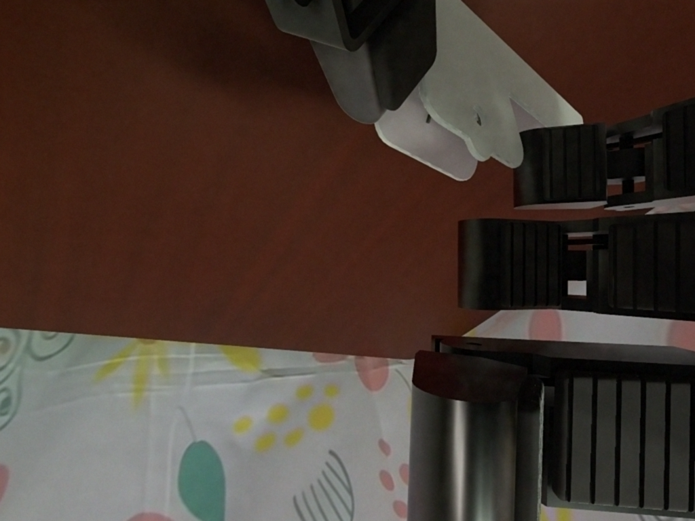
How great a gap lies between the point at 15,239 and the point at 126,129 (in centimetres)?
11.6

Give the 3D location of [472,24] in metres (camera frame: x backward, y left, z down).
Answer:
(-0.111, -0.036, -0.068)

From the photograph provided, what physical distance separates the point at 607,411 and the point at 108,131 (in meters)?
0.231

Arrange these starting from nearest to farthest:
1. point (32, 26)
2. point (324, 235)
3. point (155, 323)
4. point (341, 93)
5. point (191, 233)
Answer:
1. point (341, 93)
2. point (32, 26)
3. point (191, 233)
4. point (324, 235)
5. point (155, 323)

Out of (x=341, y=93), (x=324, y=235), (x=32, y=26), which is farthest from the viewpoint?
(x=324, y=235)

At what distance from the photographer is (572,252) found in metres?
0.104

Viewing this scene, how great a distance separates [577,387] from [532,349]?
11 millimetres

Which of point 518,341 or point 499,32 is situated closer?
point 518,341

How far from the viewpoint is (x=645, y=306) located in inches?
3.50

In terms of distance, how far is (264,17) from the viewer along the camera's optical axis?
0.169 m

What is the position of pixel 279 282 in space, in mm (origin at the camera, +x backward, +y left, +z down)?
(-329, 59, 19)

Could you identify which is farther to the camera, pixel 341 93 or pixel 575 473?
pixel 341 93

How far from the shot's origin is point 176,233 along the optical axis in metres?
0.260

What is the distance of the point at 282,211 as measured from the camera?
26.4cm

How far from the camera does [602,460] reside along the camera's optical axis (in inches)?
2.38

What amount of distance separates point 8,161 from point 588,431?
26.6 centimetres

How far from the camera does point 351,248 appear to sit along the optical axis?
0.312 meters

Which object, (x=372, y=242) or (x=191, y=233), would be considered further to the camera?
(x=372, y=242)

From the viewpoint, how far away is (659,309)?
87 millimetres

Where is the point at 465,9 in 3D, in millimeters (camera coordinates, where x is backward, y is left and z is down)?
(-110, -34, -72)

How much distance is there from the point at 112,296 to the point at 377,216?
21.7 centimetres

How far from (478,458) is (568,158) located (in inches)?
3.84

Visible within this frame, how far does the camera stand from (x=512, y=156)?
110 mm
